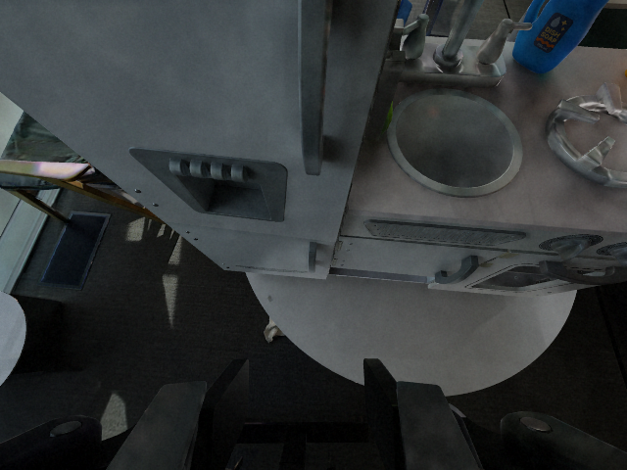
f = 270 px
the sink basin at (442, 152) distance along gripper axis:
27.3cm.
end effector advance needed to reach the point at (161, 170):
13.5cm.
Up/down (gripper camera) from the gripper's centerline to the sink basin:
Up.
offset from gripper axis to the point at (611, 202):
34.0cm right, 11.6cm up.
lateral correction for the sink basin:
Right.
